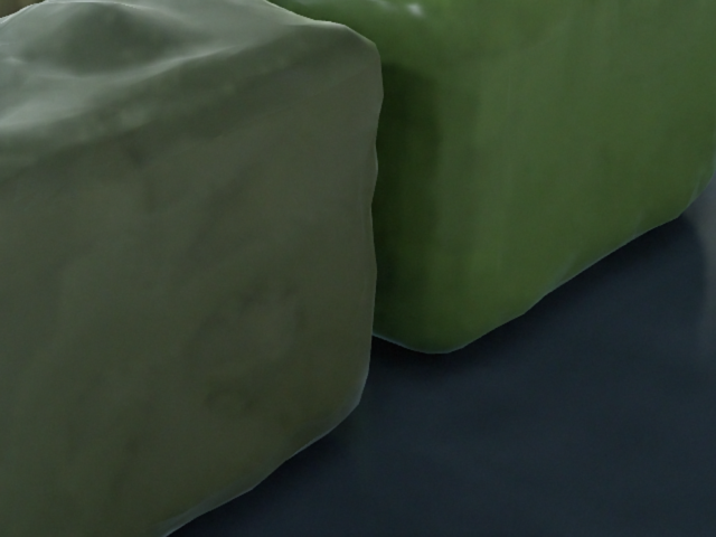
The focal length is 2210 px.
Operator: Give me the range from the camera to the spot at (x=534, y=439).
Robot: 633 mm.
Operator: Find the distance between the spot at (x=301, y=295) and the camera.
Robot: 577 mm.
Operator: does the spot at (x=491, y=112) exceed 300 mm in distance from the camera
Write 1 for yes and 0 for no.
Robot: 1
Operator: Find out if the spot at (x=424, y=505) is farther than 300 mm from the camera
Write 1 for yes and 0 for no.
Robot: 1
Operator: What is the depth value of the spot at (x=451, y=220)?
Robot: 636 mm.
